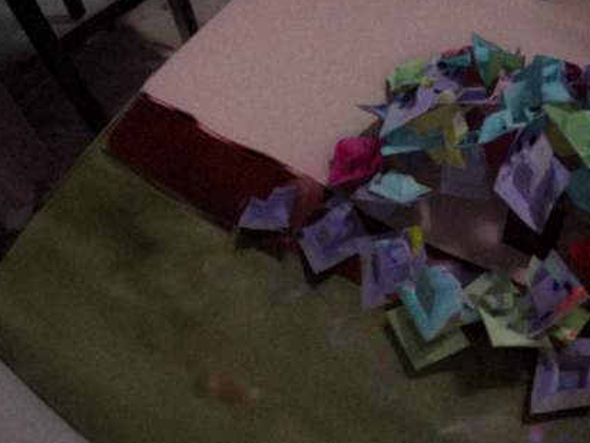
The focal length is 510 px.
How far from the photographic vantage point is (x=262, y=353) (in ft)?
1.184

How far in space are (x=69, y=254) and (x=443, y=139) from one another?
0.324 meters

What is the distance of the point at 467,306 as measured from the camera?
33.8 cm

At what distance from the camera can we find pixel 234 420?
1.113 feet

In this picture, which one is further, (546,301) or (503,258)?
(503,258)

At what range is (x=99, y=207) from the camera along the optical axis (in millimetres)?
433

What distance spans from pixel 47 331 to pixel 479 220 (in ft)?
1.182

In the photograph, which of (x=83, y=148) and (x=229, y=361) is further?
(x=83, y=148)

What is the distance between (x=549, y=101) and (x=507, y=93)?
0.110 feet

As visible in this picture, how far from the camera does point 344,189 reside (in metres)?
0.412

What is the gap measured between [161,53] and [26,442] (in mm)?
1145

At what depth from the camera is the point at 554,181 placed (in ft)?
1.038

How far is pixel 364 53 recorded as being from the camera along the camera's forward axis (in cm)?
49.0

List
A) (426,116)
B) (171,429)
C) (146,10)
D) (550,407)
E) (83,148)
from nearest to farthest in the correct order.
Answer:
1. (550,407)
2. (171,429)
3. (426,116)
4. (83,148)
5. (146,10)

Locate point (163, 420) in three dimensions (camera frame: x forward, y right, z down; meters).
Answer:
(0.343, -0.097, 0.141)

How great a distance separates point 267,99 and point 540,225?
27.2 centimetres

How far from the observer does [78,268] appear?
1.331 ft

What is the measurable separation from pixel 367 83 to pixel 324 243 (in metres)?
0.177

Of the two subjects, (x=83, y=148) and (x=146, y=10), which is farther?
(x=146, y=10)

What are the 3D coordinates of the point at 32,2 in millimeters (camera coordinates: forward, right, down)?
(792, -493, -371)

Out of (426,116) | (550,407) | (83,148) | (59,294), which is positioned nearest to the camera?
(550,407)

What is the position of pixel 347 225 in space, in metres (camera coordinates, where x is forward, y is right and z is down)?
(0.379, 0.039, 0.003)

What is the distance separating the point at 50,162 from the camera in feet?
3.128
